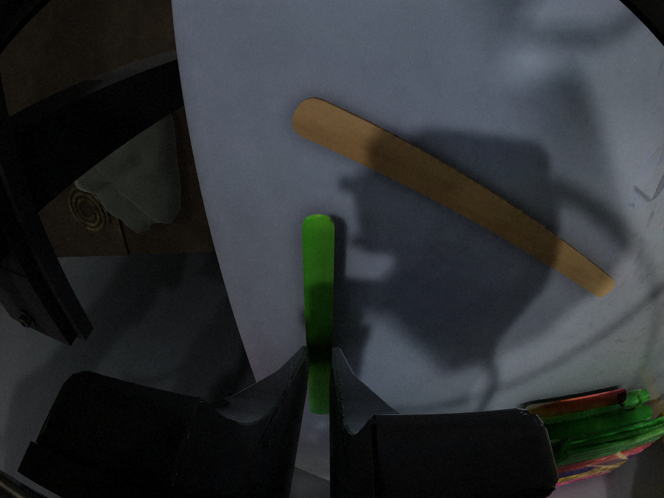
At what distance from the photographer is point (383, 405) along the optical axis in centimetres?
7.8

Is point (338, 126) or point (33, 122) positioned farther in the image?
point (33, 122)

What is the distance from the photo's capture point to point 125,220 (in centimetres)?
47.2

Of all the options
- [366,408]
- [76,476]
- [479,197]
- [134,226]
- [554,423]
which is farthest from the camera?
[134,226]

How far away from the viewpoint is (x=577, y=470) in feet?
0.584

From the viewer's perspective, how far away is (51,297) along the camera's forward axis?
15.8cm

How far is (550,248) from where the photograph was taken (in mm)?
102

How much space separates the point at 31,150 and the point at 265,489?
0.209 m

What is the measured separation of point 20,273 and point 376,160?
198mm

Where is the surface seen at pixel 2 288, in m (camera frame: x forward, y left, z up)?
(0.154, 0.222, -0.027)

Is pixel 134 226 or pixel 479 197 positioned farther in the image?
pixel 134 226

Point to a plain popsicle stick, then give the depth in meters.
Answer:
[491,211], 0.098 meters

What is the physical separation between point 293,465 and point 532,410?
0.493 feet

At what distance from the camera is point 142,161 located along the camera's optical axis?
0.412m

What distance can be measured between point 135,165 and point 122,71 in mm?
216

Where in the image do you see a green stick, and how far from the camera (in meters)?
(318, 354), 0.140 meters

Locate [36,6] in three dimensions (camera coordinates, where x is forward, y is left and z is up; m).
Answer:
(0.008, 0.013, 0.011)

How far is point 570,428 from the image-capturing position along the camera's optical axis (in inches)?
6.43

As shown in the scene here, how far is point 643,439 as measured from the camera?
14.4 centimetres
